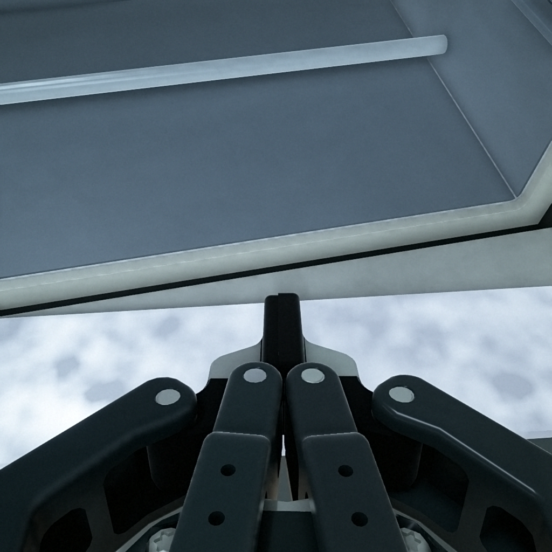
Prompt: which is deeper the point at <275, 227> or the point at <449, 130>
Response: The point at <449, 130>

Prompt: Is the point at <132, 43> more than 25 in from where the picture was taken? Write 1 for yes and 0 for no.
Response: 0

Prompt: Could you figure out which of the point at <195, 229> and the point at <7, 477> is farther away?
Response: The point at <195, 229>

